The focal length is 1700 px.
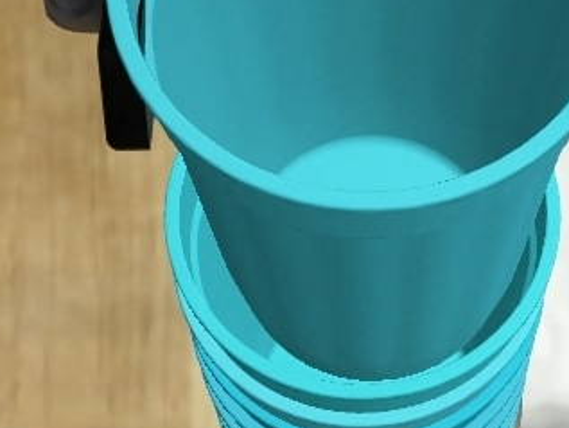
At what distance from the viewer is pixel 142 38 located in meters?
0.254

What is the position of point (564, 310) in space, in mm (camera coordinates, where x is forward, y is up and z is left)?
(518, -30, -86)

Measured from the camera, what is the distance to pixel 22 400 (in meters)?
0.533

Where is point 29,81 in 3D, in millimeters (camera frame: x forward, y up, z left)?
(577, 44, 84)

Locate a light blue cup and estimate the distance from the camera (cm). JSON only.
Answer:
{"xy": [492, 392], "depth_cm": 33.9}

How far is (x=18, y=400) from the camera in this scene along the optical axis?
533 mm

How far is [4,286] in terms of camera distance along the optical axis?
1.798ft

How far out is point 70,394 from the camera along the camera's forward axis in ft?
1.747

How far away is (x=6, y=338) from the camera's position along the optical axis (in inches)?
21.30

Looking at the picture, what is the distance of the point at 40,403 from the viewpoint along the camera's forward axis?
1.745ft

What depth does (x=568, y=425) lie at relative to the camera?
0.512 m
